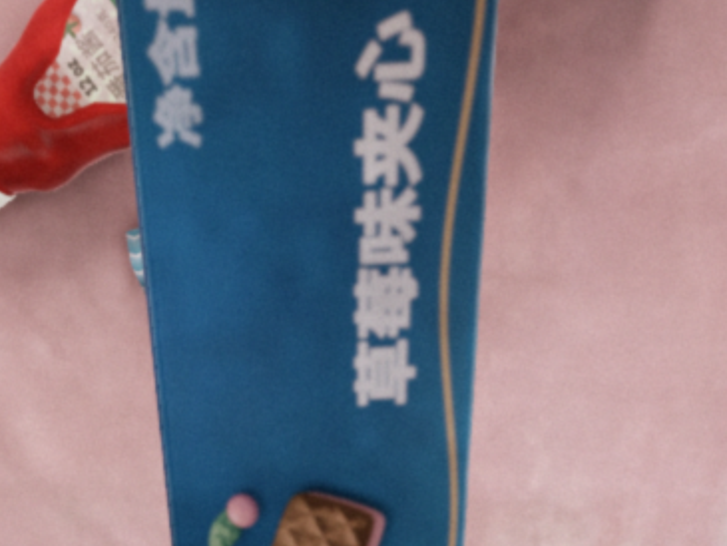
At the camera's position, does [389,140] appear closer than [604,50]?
Yes

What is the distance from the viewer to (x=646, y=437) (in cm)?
42.8

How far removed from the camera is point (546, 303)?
1.328 ft

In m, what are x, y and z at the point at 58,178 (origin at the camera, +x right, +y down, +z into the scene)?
(-0.151, -0.046, 0.338)

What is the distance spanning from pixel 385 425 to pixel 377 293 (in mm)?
19

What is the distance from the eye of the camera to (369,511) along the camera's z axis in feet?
0.321

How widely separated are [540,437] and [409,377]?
0.355m

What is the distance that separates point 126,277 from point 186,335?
31.3 cm

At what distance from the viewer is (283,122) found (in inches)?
3.36

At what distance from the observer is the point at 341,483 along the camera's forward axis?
3.80 inches

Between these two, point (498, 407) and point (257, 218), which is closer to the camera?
point (257, 218)

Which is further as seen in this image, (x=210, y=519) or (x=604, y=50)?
(x=604, y=50)

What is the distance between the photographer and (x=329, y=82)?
0.085m

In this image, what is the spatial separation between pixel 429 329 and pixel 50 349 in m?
0.354

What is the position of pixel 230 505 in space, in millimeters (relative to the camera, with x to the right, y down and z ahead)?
(-19, 34, 96)

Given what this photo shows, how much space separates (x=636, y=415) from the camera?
1.391 ft

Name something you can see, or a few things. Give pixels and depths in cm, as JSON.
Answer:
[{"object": "blue cookie box", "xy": [319, 84], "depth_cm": 8.5}]

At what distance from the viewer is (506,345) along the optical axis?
0.408 meters
